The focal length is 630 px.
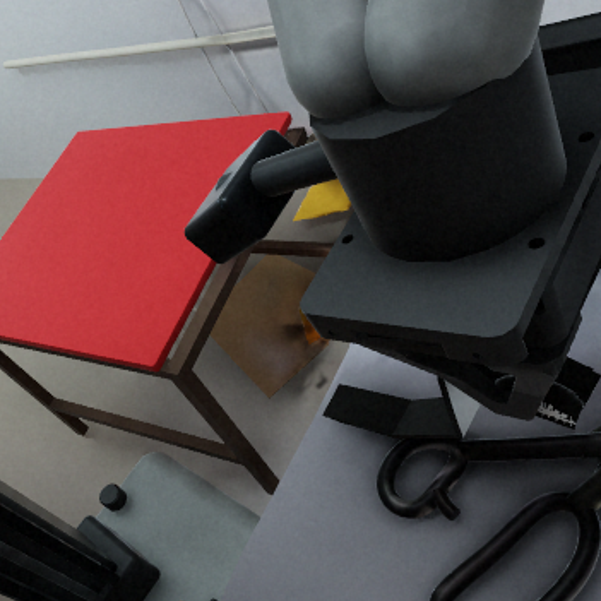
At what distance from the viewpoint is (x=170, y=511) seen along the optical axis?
98.5 centimetres

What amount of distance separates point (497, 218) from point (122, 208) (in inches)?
39.18

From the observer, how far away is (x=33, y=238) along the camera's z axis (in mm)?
1129

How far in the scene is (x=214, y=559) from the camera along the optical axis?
0.915 metres

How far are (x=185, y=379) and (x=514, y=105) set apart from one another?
2.427ft

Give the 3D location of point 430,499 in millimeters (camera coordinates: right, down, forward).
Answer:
(63, 104, 340)

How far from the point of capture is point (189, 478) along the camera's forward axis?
102.2 cm

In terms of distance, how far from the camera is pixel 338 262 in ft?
0.686

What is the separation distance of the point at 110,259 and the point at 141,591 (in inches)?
20.60

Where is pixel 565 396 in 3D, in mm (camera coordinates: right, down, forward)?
(91, 36, 249)

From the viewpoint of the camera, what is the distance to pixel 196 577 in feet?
2.966

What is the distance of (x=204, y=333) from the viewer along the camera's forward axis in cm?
88.7

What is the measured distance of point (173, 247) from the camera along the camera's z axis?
3.216 ft

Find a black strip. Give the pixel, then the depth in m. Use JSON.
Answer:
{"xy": [353, 410], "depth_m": 0.389}

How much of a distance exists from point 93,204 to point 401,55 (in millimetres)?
1067
